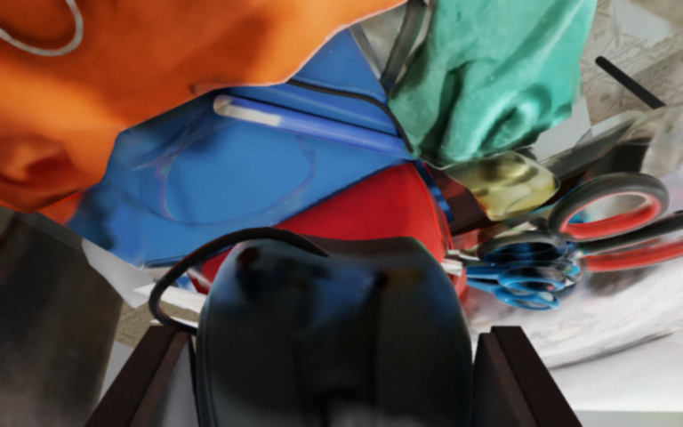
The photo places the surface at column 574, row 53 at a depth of 9 inches.
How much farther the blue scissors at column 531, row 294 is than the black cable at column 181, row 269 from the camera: 6 inches.
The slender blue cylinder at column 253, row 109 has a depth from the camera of 9 inches.
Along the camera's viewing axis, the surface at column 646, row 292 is 10 inches out.
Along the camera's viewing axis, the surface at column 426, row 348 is 3 inches out.
